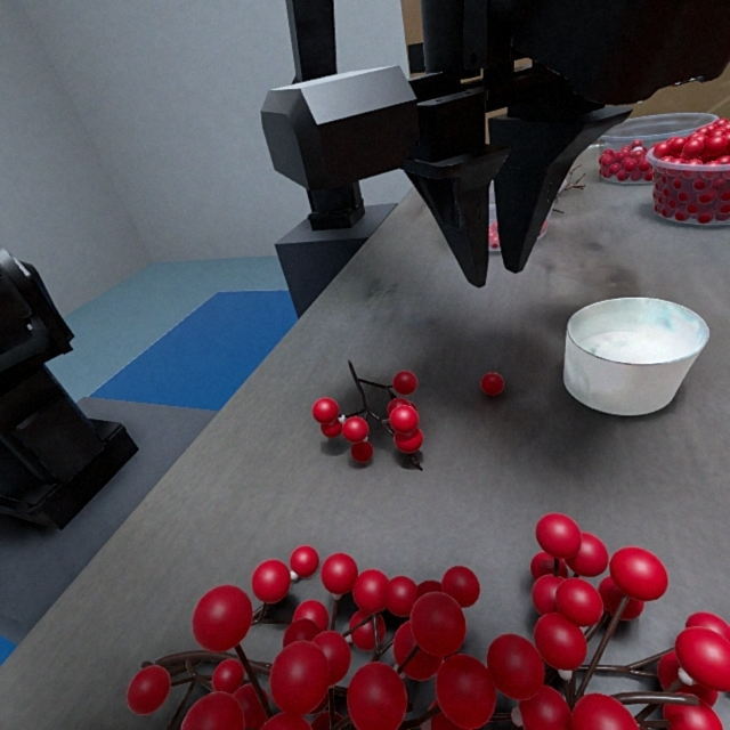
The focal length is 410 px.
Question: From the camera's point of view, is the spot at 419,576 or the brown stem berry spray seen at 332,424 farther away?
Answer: Of the pair the brown stem berry spray seen at 332,424 and the spot at 419,576, the one farther out is the brown stem berry spray seen at 332,424.

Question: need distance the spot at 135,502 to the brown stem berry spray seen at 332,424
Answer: The brown stem berry spray seen at 332,424 lies at a distance from the spot at 135,502 of about 122 millimeters.

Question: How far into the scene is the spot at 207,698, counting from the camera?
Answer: By my estimate, the spot at 207,698 is 95 millimeters from the camera.

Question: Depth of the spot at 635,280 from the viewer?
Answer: The spot at 635,280 appears at a camera distance of 316 millimeters.

